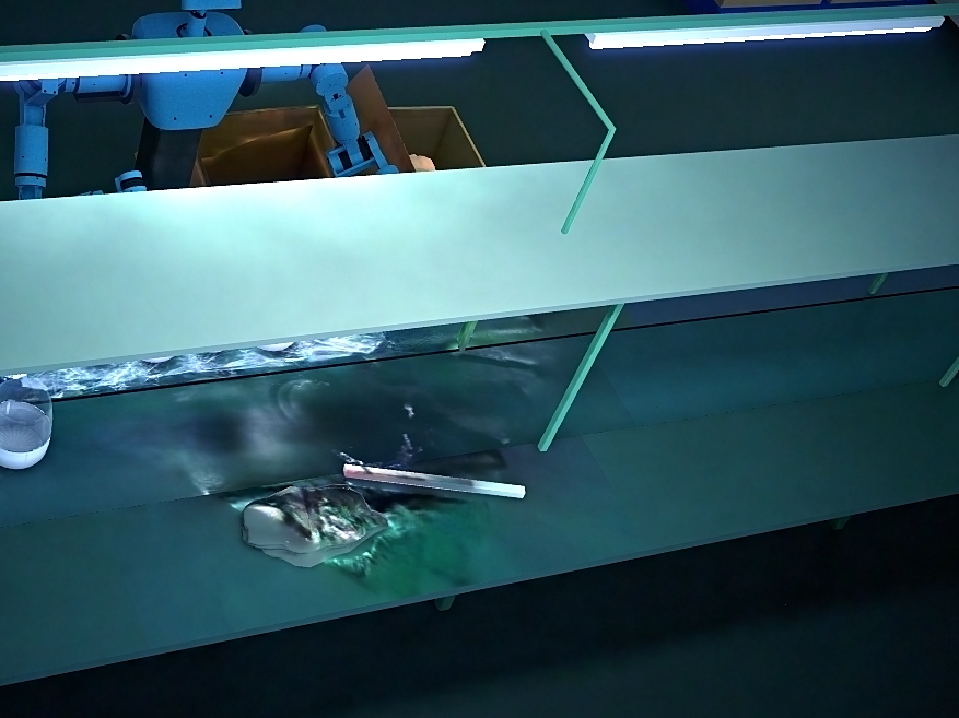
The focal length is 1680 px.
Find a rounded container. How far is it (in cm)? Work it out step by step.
Pixel: (30, 430)
Opposite edges: (11, 468), (24, 379)
Span in pixels = sqrt((24 - 11)^2 + (468 - 379)^2) = 90 px
Actual span ≈ 21.8 cm
Depth = focal length * actual span / span in pixels = 1680 * 21.8 / 90 = 406.9 cm
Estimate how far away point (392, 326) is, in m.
3.841
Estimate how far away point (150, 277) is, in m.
3.725
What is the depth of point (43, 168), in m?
4.237
